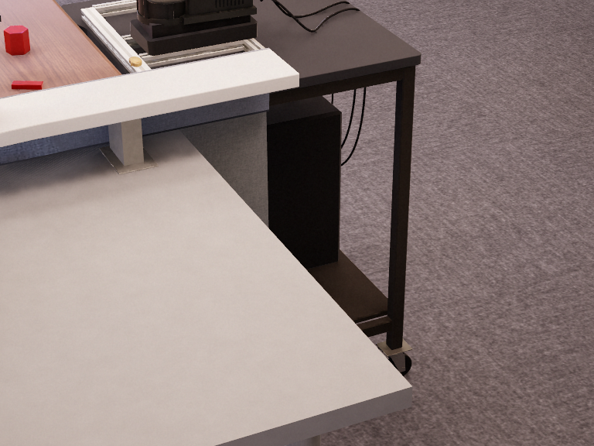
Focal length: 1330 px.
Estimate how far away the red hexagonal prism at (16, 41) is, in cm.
233.9
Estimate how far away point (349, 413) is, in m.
1.429
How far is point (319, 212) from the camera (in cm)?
264.0
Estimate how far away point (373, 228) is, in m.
3.157
